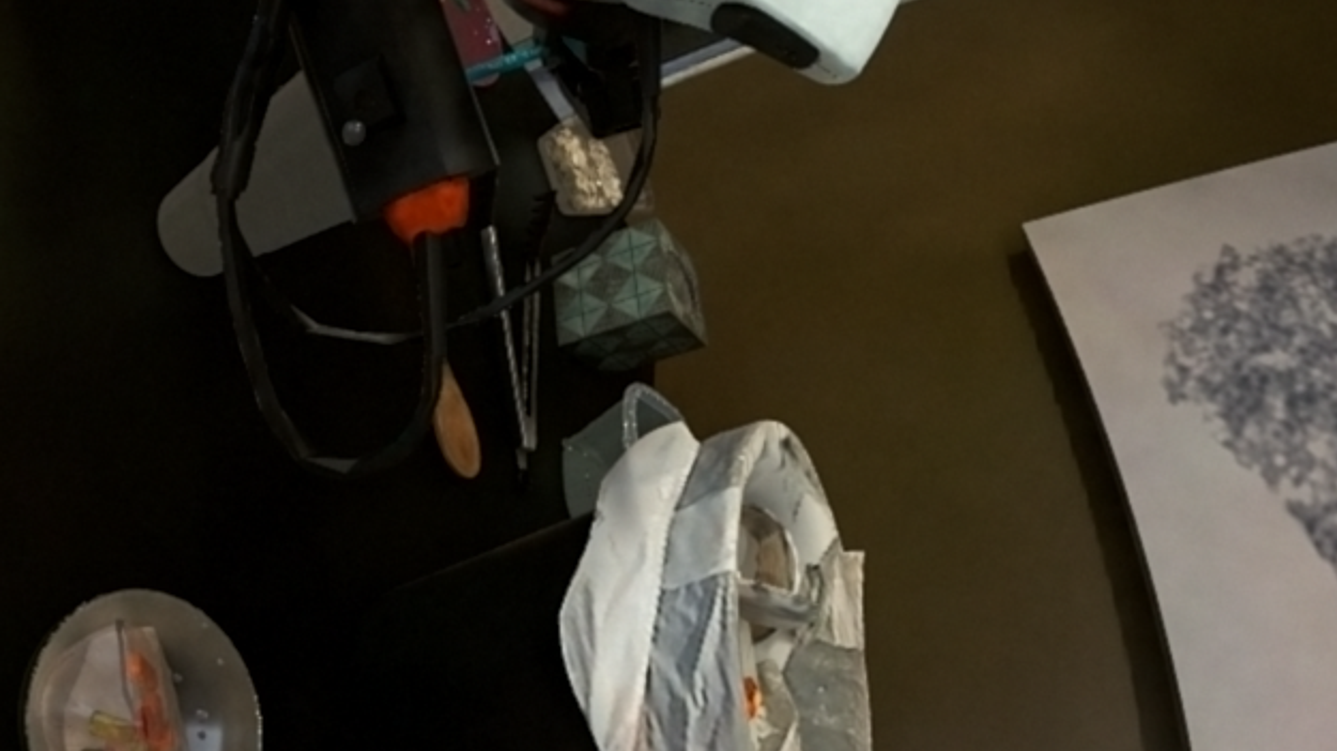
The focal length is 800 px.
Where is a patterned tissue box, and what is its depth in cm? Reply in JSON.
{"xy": [627, 317], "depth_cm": 80.8}
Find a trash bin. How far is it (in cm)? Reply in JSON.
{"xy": [544, 692], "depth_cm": 36.5}
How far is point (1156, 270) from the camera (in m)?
0.743
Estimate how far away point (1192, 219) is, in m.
0.752
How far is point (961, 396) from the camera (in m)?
0.836
